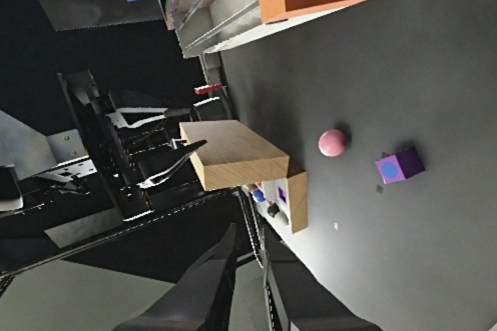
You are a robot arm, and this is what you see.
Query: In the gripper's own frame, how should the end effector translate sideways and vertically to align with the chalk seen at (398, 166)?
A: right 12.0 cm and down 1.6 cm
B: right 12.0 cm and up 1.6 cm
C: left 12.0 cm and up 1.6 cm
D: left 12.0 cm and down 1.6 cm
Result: B
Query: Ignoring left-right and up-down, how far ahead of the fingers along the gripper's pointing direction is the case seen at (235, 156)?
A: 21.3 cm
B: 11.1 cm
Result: A
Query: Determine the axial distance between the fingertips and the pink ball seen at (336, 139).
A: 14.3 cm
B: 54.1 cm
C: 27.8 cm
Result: A
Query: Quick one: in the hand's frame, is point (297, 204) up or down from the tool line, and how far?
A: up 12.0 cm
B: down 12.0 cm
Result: B
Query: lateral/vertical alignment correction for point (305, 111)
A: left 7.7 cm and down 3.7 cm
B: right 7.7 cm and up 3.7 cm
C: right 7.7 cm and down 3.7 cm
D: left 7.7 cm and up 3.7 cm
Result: B
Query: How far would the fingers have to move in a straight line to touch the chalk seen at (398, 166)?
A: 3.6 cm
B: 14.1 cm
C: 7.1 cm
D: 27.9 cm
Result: B
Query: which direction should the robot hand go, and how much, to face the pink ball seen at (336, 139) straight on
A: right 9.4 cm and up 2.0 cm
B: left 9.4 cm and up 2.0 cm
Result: A
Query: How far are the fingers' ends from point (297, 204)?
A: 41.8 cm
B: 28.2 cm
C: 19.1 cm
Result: B
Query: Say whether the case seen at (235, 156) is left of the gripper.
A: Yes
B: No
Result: A
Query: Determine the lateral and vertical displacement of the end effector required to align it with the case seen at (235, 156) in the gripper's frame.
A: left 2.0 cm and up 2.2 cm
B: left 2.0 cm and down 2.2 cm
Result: B
